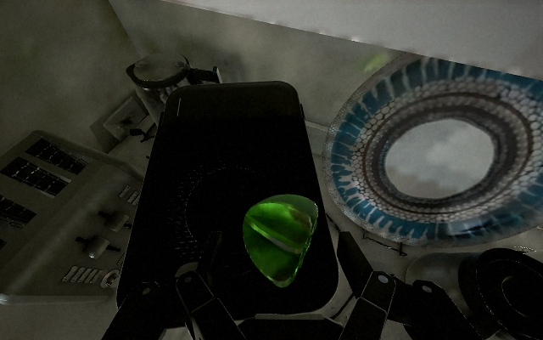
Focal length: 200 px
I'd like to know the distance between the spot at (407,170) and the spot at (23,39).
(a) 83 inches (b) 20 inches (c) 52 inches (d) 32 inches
d
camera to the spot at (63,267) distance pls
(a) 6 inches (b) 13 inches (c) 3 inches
b
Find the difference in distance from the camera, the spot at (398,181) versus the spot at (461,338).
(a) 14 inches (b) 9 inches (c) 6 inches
a
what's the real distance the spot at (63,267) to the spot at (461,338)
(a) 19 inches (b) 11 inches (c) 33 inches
a
